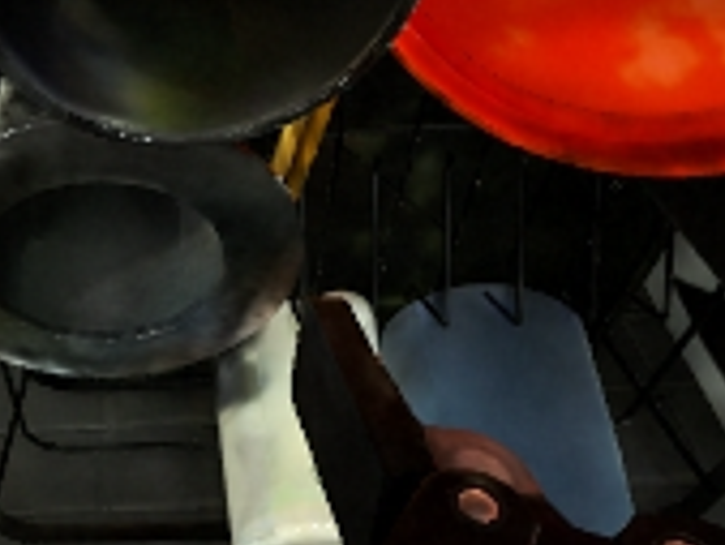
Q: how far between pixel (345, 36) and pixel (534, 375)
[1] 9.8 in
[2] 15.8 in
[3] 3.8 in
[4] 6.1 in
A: [1] 9.8 in
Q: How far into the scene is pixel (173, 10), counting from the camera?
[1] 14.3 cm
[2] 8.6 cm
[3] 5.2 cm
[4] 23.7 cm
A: [1] 14.3 cm
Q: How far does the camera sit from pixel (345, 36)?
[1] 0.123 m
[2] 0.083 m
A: [1] 0.123 m
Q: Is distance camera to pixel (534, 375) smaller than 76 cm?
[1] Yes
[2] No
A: [1] Yes
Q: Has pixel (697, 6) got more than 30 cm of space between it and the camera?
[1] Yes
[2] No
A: [2] No
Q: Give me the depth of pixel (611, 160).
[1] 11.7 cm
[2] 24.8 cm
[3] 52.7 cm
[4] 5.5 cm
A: [2] 24.8 cm
